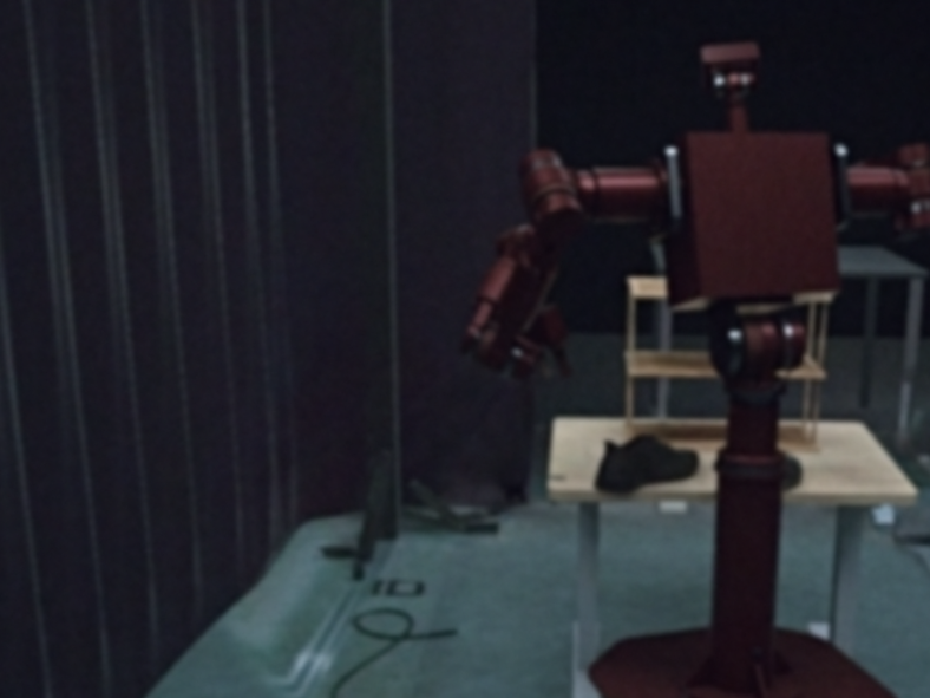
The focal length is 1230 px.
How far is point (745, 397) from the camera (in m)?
2.308
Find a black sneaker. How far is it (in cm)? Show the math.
Location: (660, 468)
Edges: (640, 434), (648, 485)
Size in the image = √((648 - 640)² + (485 - 434)²) = 52 px
Actual size ≈ 11.1 cm
Depth = focal length · actual size / size in the image = 1230 · 11.1 / 52 = 262.6 cm
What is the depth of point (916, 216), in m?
2.410
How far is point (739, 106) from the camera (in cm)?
231.5
